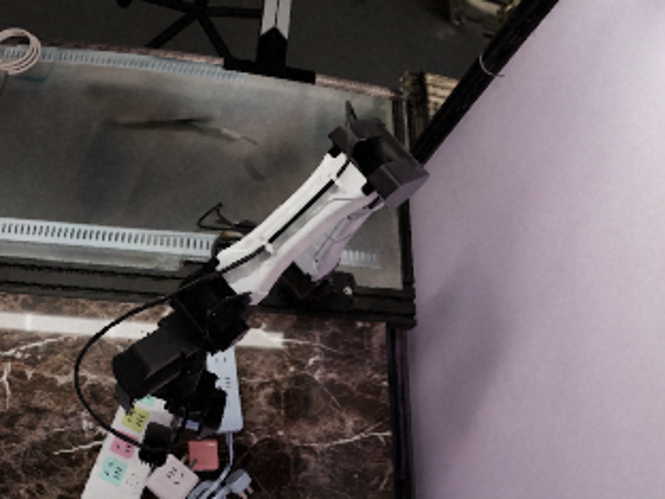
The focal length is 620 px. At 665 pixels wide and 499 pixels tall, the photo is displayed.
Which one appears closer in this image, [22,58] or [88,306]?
[88,306]

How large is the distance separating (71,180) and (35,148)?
0.099 metres

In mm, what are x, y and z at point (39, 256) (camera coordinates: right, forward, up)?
(-476, 928, -2)

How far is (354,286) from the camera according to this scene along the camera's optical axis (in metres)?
1.067

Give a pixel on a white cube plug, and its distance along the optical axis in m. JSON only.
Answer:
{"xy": [180, 480], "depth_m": 0.797}

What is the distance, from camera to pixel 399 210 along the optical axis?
1.165 metres

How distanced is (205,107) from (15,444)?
676 millimetres

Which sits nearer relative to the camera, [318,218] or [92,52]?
[318,218]

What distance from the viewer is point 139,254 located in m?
0.979

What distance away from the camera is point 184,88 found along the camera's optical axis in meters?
1.140

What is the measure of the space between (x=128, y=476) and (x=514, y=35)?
2.697ft

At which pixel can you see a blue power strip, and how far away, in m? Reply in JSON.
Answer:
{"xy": [222, 367], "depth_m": 0.914}

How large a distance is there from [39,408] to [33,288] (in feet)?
0.623

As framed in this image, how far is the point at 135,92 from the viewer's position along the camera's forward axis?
3.628 ft

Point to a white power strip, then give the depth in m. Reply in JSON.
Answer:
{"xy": [126, 483], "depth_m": 0.799}

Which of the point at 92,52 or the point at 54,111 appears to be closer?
the point at 54,111

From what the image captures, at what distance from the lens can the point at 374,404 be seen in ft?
3.236

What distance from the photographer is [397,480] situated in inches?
38.62

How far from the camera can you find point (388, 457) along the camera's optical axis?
3.128ft

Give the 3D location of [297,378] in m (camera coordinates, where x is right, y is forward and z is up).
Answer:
(-0.058, 0.969, -0.204)
